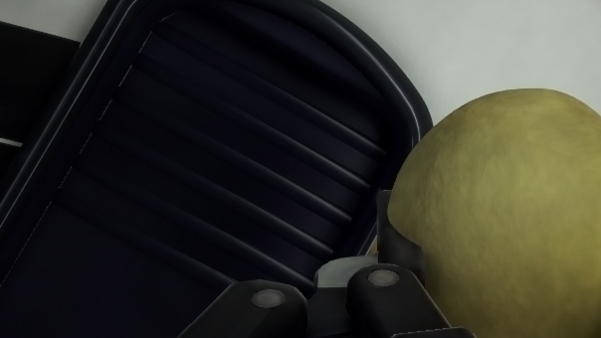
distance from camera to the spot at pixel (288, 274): 366 millimetres
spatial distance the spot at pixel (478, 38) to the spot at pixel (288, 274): 143 millimetres
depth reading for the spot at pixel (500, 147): 138 millimetres
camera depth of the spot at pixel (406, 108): 342 millimetres
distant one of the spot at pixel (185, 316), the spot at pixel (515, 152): The spot at pixel (185, 316)
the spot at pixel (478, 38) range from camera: 377 millimetres
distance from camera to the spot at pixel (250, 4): 344 millimetres
